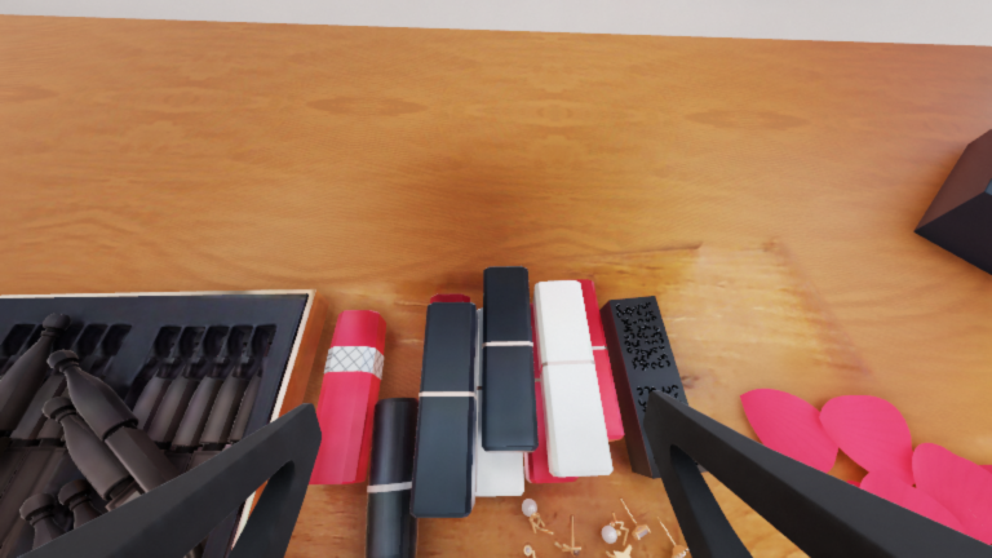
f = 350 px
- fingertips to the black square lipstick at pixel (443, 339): left 1.6 cm / up 0.3 cm / forward 3.7 cm
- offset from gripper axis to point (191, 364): left 13.4 cm / down 2.0 cm
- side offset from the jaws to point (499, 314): right 0.7 cm
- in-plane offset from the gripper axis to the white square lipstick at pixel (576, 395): right 3.4 cm / down 1.3 cm
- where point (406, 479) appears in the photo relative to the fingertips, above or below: below
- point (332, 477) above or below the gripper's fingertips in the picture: below
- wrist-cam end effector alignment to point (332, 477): left 5.9 cm / down 4.5 cm
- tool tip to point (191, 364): 14.6 cm
